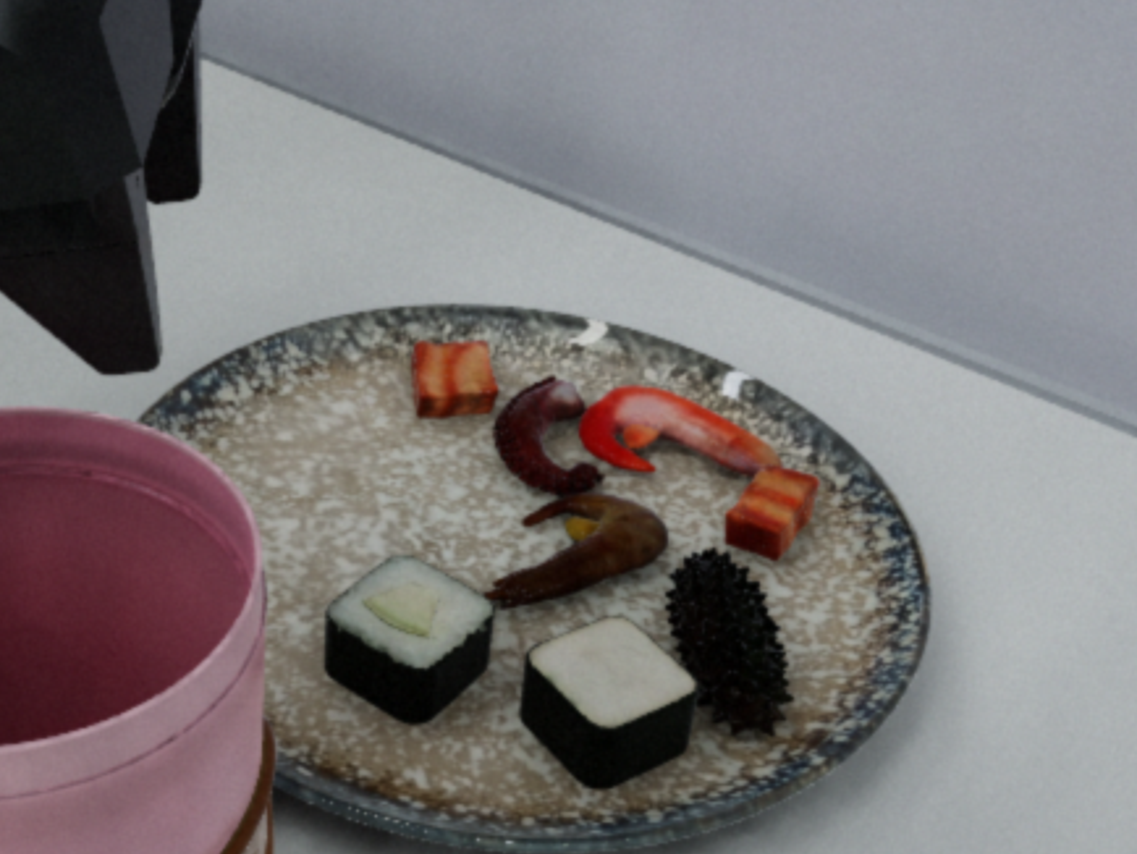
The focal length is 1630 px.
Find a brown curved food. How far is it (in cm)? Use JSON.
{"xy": [609, 533], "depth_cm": 54.3}
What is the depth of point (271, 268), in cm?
72.8
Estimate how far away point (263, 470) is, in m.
0.583
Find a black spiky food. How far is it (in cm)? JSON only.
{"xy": [719, 643], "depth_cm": 49.1}
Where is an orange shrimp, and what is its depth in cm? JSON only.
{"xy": [711, 436], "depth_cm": 59.4}
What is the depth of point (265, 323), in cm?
69.0
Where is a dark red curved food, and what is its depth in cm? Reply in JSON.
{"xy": [554, 404], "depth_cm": 60.4}
